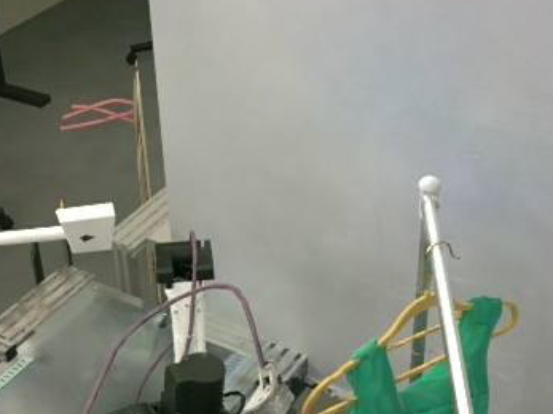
- Looking at this photo, what's the depth of point [402, 406]?
(1) 0.75 m
(2) 1.42 m
- 2
- What's the range from the camera to the yellow hanger seen at [421, 304]?
(1) 0.92 m
(2) 0.61 m
(3) 1.40 m
- 3
- how about point [26, 386], is it farther than 3 m from the camera
(1) No
(2) Yes
- 1
- So how far away from us is point [217, 349] in this picture?
(1) 2.06 m
(2) 4.05 m
- 1
